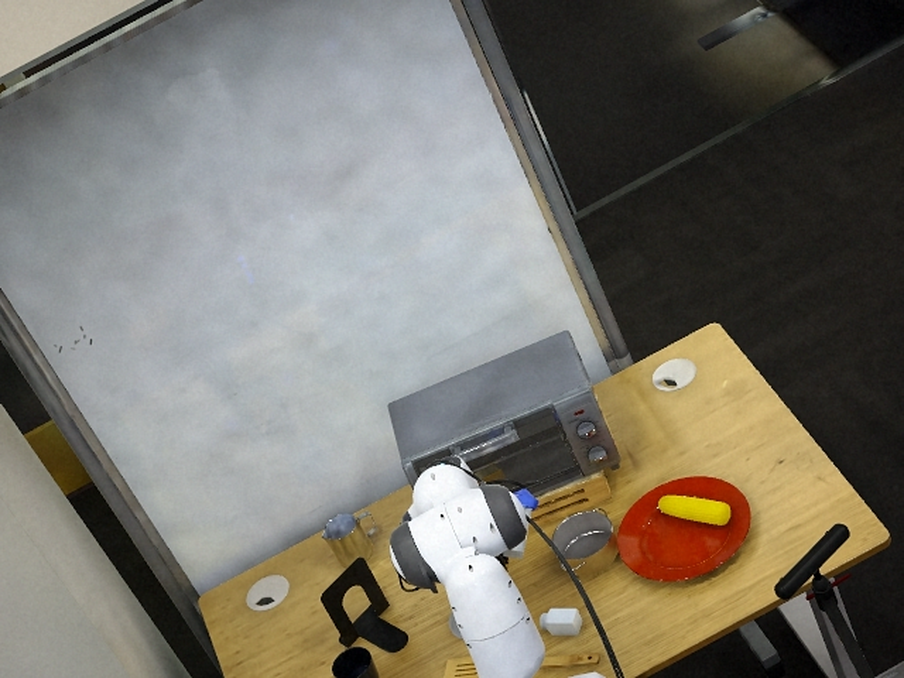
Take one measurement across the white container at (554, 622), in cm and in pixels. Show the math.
Real span ≈ 7.7 cm
Opposite edges: (539, 622), (581, 622)
Apparent span = 581 − 539 = 42 px
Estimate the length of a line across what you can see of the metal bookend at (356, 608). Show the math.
Real span ≈ 16.3 cm
Opposite edges: (339, 577), (379, 648)
Apparent span = √((379 − 339)² + (648 − 577)²) = 81 px
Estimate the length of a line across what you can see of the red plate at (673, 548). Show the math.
Real span ≈ 25.5 cm
Opposite edges: (623, 559), (745, 498)
Apparent span = √((745 − 623)² + (559 − 498)²) = 136 px
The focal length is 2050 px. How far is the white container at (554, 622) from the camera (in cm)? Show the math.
Distance = focal length × real span / apparent span = 2050 × 7.7 / 42 = 375.8 cm
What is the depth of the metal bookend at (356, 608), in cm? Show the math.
Distance = focal length × real span / apparent span = 2050 × 16.3 / 81 = 412.5 cm
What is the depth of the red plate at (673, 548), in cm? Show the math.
Distance = focal length × real span / apparent span = 2050 × 25.5 / 136 = 384.4 cm
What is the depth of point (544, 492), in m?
3.945
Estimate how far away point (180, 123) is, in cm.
371.4
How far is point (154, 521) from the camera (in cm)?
410.9
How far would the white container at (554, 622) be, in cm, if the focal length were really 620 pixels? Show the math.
Distance = focal length × real span / apparent span = 620 × 7.7 / 42 = 113.7 cm
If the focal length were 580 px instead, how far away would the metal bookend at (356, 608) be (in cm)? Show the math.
Distance = focal length × real span / apparent span = 580 × 16.3 / 81 = 116.7 cm
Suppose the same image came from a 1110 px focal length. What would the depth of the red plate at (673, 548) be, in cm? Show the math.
Distance = focal length × real span / apparent span = 1110 × 25.5 / 136 = 208.1 cm
